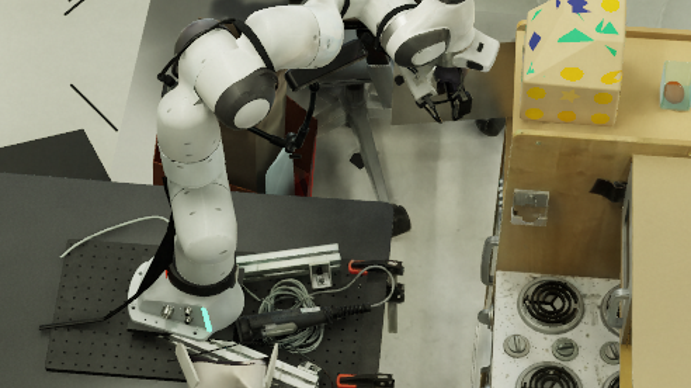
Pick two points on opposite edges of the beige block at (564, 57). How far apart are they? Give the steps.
Physical size ~ 19.0 cm
Opposite edges: (522, 54), (623, 62)
Size in the image = sqrt((623 - 522)**2 + (62 - 54)**2) = 101 px
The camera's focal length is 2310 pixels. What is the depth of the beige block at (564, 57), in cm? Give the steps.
Distance from the camera = focal length * physical size / size in the image = 2310 * 19.0 / 101 = 434.6 cm
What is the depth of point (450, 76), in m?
4.249
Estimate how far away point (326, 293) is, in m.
4.509
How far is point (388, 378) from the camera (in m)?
4.358
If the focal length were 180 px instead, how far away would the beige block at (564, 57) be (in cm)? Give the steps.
Distance from the camera = focal length * physical size / size in the image = 180 * 19.0 / 101 = 33.9 cm
